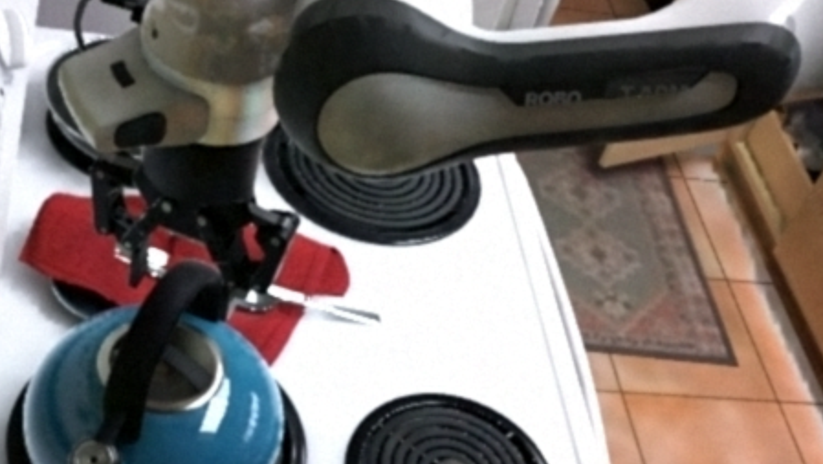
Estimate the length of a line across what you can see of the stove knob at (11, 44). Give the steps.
True size ~ 5.2 cm
Opposite edges: (4, 9), (16, 69)
Size in pixels = sqrt((16 - 4)**2 + (69 - 9)**2) = 61 px
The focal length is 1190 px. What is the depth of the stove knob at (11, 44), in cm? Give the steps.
Depth = focal length * true size / size in pixels = 1190 * 5.2 / 61 = 101.4 cm
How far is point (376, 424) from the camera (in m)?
1.064
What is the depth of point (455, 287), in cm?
121.3
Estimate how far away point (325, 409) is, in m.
1.070
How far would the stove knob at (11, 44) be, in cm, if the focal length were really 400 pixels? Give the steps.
Depth = focal length * true size / size in pixels = 400 * 5.2 / 61 = 34.1 cm
